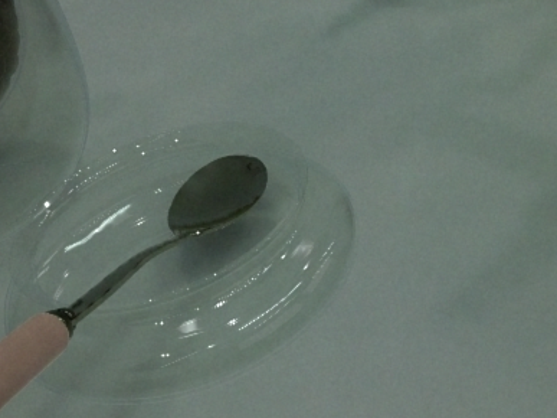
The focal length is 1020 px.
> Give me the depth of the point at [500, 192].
10.2 inches
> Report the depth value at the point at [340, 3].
15.2 inches
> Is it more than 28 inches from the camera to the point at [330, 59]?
nope
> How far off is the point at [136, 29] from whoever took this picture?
16.6 inches
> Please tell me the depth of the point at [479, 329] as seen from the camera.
8.7 inches
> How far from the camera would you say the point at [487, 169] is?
10.6 inches
